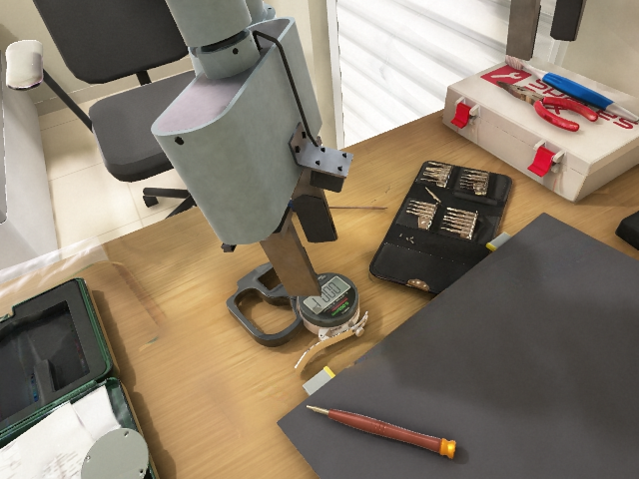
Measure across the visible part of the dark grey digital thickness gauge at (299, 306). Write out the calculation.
Real size ≈ 10.2 cm
Endpoints: (252, 338), (346, 276)
Size in pixels = √((346 - 252)² + (338 - 276)²) = 113 px
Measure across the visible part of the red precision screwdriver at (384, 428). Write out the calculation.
Real size ≈ 10.3 cm
Endpoints: (314, 406), (455, 450)
Size in pixels = √((455 - 314)² + (450 - 406)²) = 148 px
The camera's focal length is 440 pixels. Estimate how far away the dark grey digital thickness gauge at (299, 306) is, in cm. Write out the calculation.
Depth = focal length × real size / size in pixels = 440 × 10.2 / 113 = 39.7 cm
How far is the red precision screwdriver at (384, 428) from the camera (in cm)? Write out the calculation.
Depth = focal length × real size / size in pixels = 440 × 10.3 / 148 = 30.6 cm
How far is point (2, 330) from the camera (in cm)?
41.9
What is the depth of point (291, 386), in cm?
37.2
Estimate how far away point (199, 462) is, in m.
0.34
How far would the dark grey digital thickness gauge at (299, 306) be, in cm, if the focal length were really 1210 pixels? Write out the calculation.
Depth = focal length × real size / size in pixels = 1210 × 10.2 / 113 = 109.2 cm
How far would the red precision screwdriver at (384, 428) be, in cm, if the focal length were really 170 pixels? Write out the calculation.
Depth = focal length × real size / size in pixels = 170 × 10.3 / 148 = 11.8 cm
